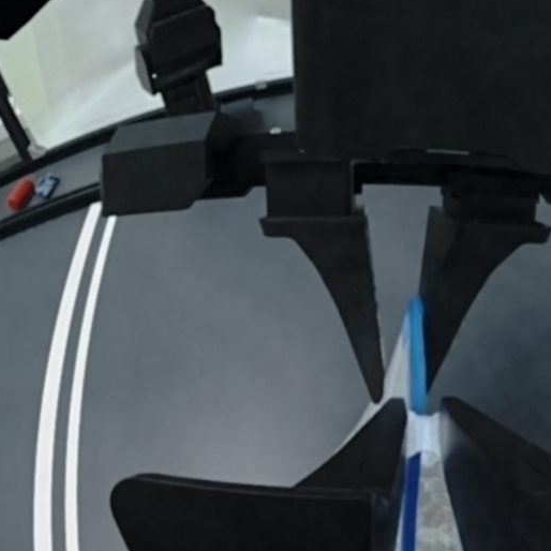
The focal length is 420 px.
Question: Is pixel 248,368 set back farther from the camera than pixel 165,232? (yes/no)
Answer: No

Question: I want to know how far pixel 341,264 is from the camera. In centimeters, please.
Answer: 12.0cm

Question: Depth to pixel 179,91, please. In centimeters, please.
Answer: 41.4cm

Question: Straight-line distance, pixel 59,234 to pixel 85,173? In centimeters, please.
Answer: 12.4cm

